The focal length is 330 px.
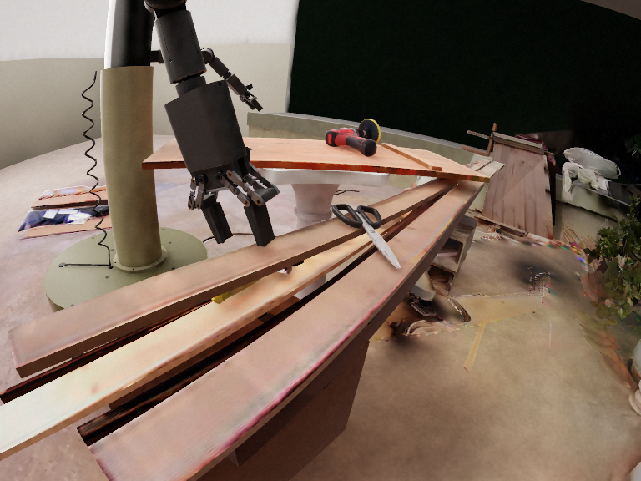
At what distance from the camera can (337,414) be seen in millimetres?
580

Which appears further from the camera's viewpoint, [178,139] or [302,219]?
[302,219]

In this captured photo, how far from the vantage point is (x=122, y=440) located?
6.43 inches

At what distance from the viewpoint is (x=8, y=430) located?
19.8cm

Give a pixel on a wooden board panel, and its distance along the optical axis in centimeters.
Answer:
(281, 157), 76.2 centimeters

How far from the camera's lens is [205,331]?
42.5 centimetres

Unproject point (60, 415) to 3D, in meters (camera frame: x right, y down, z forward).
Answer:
(-0.291, 0.196, 0.246)

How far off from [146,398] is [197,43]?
0.378m

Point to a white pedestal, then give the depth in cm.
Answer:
[309, 189], 86.1 cm

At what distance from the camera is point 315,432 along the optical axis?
1.743 feet

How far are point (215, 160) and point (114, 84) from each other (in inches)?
24.02

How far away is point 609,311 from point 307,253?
5.036 ft

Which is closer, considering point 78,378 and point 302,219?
point 78,378

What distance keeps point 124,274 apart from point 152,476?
88.9cm

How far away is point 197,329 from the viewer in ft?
1.394

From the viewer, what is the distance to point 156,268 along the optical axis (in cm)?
93.6

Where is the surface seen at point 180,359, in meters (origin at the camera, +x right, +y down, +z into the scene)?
(-0.179, 0.152, 0.373)

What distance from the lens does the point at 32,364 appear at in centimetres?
17.2

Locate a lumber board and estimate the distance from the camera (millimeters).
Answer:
[133,301], 270 millimeters

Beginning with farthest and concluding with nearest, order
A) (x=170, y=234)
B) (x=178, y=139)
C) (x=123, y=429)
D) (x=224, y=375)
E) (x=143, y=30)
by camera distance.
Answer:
1. (x=170, y=234)
2. (x=143, y=30)
3. (x=178, y=139)
4. (x=224, y=375)
5. (x=123, y=429)
